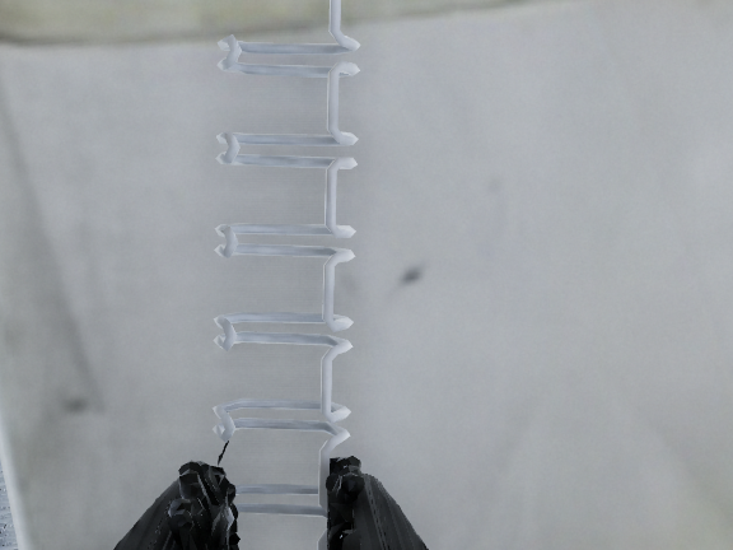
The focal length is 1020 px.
The spot at pixel (731, 238) — depth? [centimetres] No need to be exact. 14 centimetres.
what is distance of the spot at pixel (435, 33) to the camera
[centimetres] No need to be exact. 13 centimetres.
Judge whether the spot at pixel (654, 432) lies more than 6.3 centimetres away from the camera. Return a boolean. True
Estimate the camera's range to the spot at pixel (500, 299). [centimetres] No need to be exact. 13 centimetres.
Please tell me the depth of the spot at pixel (33, 194) as seen from the camera. [centimetres] No need to be exact. 12 centimetres.
From the viewpoint of this shot, is the spot at pixel (70, 450) under 30 centimetres away? Return a boolean. True
Depth estimate for the spot at pixel (447, 190), please. [centimetres] No need to be exact. 13 centimetres.
